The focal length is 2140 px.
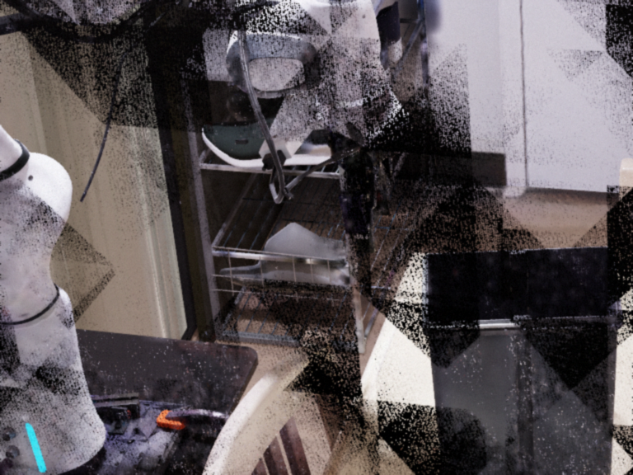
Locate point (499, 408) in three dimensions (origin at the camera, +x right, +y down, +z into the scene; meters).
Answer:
(0.209, 0.195, 2.435)

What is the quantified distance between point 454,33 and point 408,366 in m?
1.788

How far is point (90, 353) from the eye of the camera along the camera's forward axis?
3.042 metres

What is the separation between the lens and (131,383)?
2.972 meters

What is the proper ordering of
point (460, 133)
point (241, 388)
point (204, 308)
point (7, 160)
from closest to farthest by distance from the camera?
point (460, 133), point (7, 160), point (241, 388), point (204, 308)

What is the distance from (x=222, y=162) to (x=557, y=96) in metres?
0.777

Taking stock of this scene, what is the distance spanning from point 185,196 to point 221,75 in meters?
0.272

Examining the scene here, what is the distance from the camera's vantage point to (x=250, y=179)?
14.564 ft

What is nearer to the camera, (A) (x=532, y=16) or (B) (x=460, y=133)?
(B) (x=460, y=133)

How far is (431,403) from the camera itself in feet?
9.274

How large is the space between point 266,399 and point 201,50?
1.679m

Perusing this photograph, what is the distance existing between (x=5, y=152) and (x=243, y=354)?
1.897ft

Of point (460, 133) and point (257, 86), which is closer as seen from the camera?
point (460, 133)

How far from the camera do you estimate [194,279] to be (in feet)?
13.792

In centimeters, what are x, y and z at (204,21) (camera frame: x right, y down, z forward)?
(-5.5, -10.5, 104.2)

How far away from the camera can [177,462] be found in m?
2.818

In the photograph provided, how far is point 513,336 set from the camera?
7.788ft

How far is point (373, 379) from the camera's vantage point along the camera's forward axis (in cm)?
288.1

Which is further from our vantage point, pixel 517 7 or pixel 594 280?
pixel 517 7

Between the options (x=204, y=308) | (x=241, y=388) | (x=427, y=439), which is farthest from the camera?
(x=204, y=308)

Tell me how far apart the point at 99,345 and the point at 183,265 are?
3.858 ft

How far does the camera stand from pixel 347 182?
3.518 feet

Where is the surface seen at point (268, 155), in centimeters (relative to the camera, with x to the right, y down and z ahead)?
(-5.7, -9.7, 251.4)
